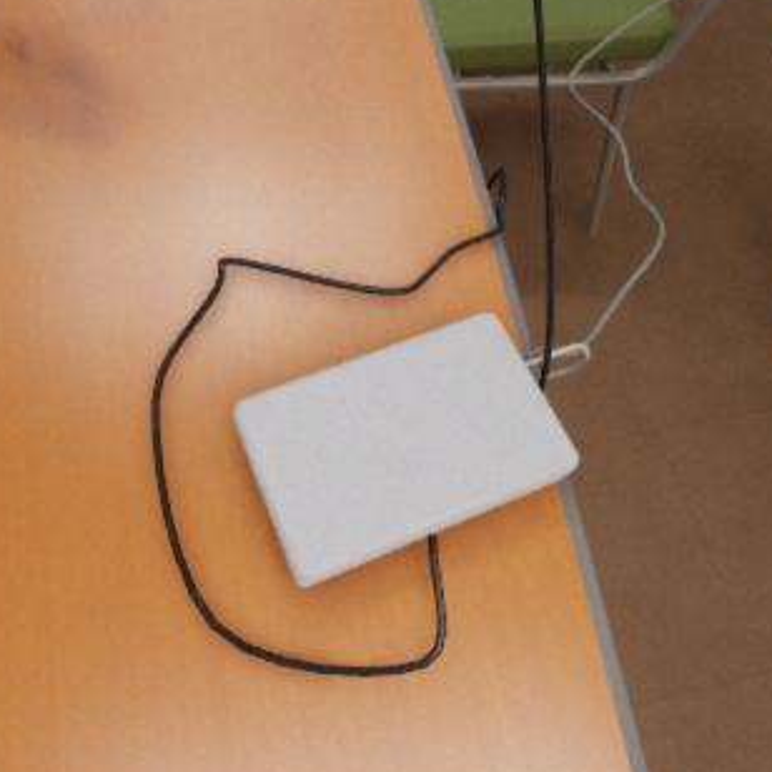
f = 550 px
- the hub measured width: 94 millimeters
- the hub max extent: 147 millimeters
